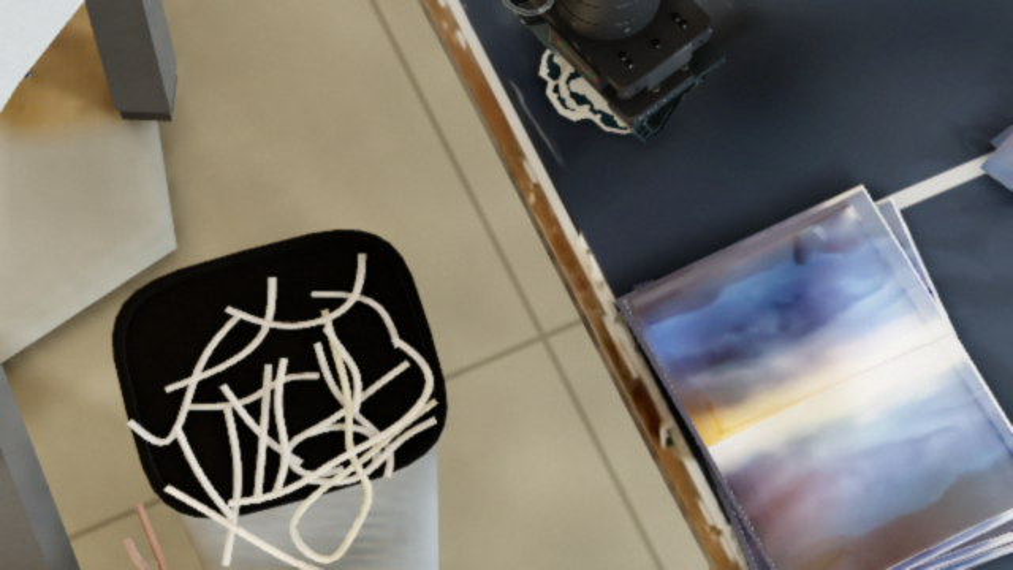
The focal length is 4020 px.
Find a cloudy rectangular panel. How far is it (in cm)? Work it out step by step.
Location: (743, 352)
Edges: (711, 468), (952, 329)
Apparent size = √((952 - 711)² + (468 - 329)²) = 278 px
Actual size ≈ 15.4 cm
Depth = focal length · actual size / apparent size = 4020 · 15.4 / 278 = 222.7 cm
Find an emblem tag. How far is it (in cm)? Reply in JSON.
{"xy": [546, 68], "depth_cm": 226.6}
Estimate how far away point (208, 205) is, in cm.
299.3
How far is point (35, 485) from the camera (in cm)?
251.9
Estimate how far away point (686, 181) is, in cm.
223.7
